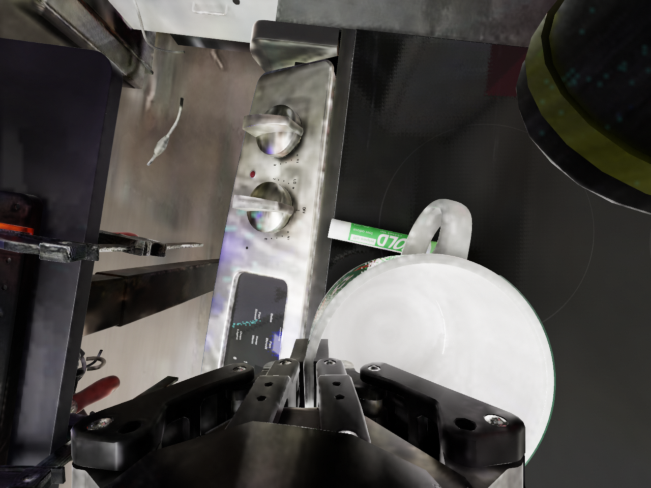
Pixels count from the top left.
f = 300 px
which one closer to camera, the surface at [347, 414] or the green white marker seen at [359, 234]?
The surface at [347, 414]
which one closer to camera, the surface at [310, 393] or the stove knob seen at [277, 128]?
The surface at [310, 393]
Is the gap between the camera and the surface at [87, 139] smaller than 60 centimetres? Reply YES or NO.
YES
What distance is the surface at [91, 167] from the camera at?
About 29.2 centimetres
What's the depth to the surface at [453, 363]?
About 21.3 centimetres
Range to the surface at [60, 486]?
About 121.0 centimetres
